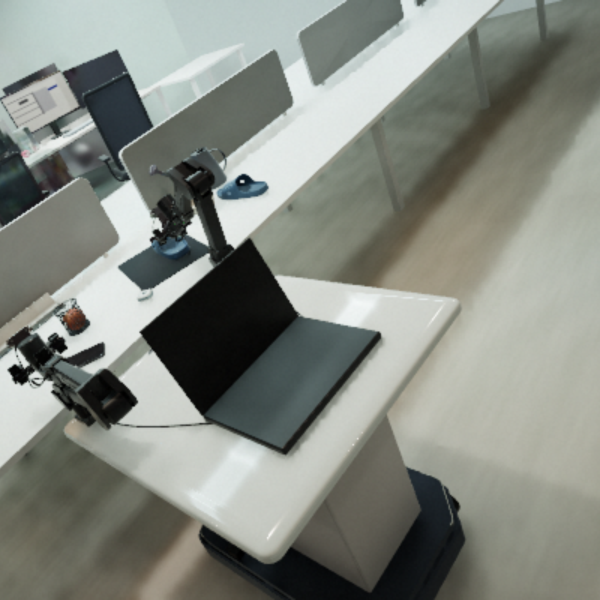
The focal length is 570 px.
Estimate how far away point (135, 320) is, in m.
1.890
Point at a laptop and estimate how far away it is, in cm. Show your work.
Pixel: (198, 338)
Edge pixels: (187, 291), (327, 404)
Apparent size = sqrt((327 - 187)^2 + (404 - 291)^2) = 180 px
Actual size: about 40.9 cm
Depth = focal length * actual size / apparent size = 570 * 40.9 / 180 = 129.5 cm
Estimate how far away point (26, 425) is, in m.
1.623
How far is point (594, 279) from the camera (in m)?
2.311
